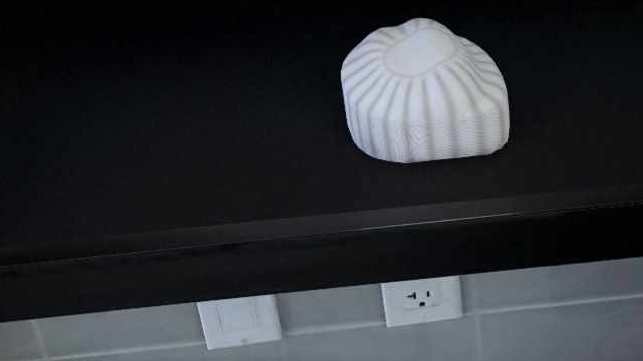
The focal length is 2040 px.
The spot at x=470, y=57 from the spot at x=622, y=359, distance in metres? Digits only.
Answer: 0.66
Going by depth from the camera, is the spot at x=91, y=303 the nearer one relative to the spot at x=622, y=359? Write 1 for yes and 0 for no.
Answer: 1
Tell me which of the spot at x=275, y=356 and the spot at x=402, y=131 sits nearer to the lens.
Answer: spot at x=402, y=131
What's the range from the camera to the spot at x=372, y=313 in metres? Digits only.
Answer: 1.87
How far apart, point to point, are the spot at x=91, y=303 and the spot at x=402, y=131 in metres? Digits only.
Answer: 0.24
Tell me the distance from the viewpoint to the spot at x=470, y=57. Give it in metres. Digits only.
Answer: 1.34
